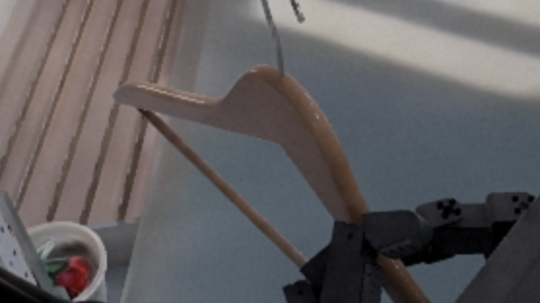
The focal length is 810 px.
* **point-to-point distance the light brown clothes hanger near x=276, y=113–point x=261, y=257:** 1.54 metres
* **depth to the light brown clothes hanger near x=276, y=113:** 0.43 metres
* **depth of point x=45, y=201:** 2.28 metres
